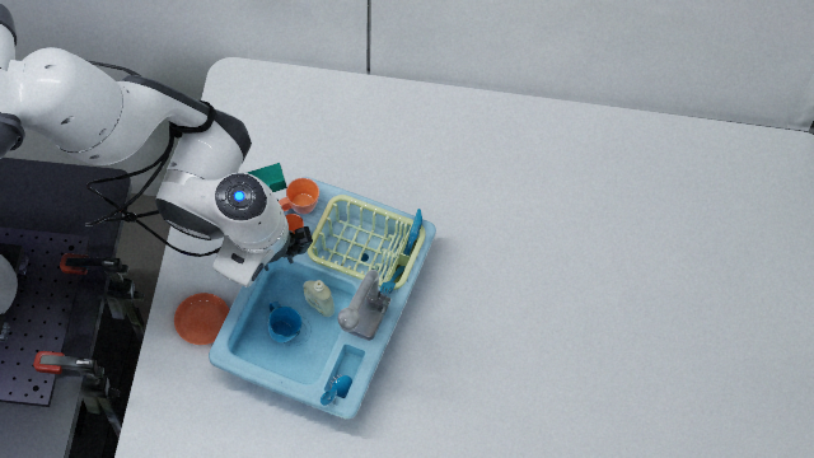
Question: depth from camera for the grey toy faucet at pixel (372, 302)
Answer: 205 cm

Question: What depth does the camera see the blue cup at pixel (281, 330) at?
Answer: 213 cm

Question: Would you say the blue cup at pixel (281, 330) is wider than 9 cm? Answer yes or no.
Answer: No

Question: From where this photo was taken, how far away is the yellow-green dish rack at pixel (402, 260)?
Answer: 216 cm

